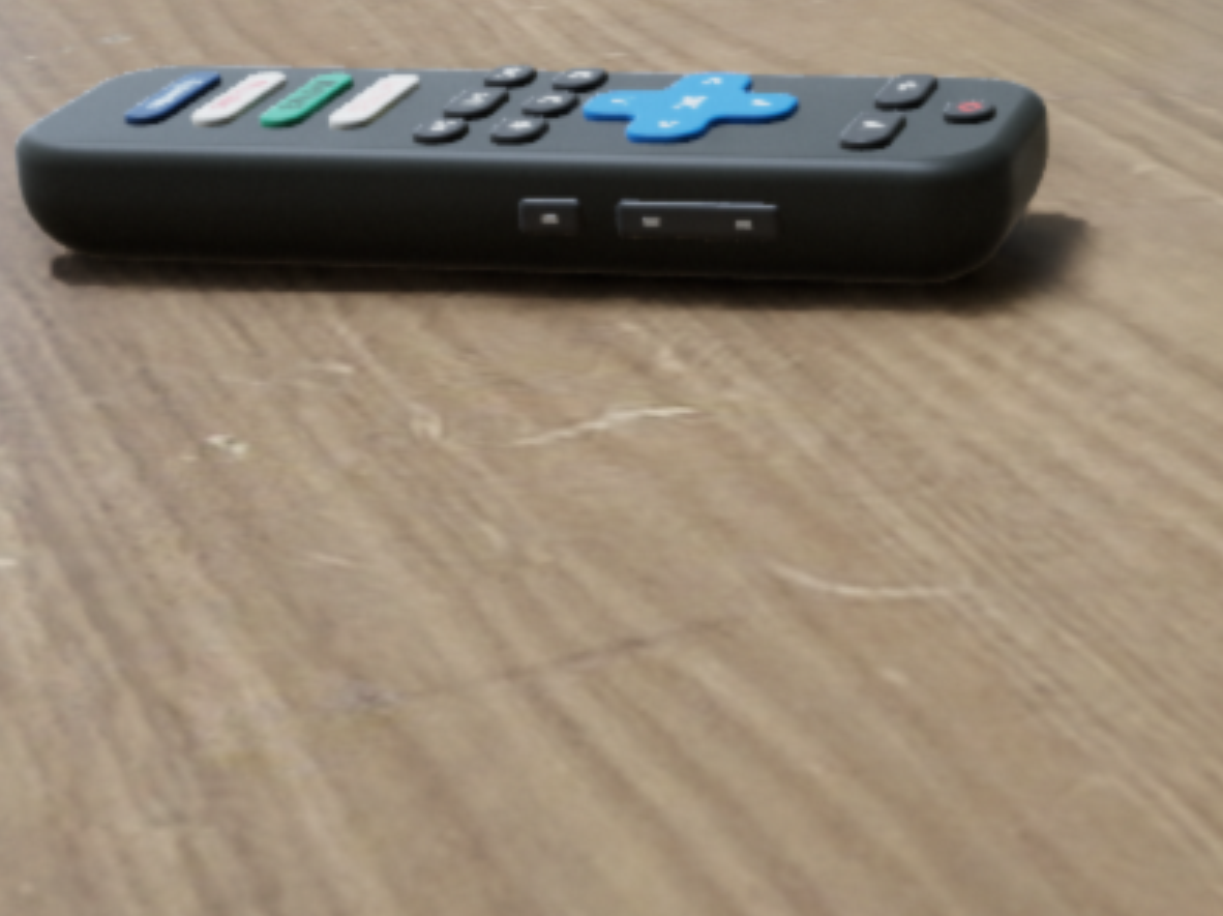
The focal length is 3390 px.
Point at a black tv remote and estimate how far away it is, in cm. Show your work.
Position in the image: (523, 166)
Edge pixels: (15, 158), (1039, 182)
Size in pixels = sqrt((1039 - 15)**2 + (182 - 158)**2) = 1024 px
Real size ~ 13.5 cm
Distance = focal length * real size / size in pixels = 3390 * 13.5 / 1024 = 44.7 cm
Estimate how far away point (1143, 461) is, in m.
0.368
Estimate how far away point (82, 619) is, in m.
0.343
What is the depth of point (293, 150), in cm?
43.5
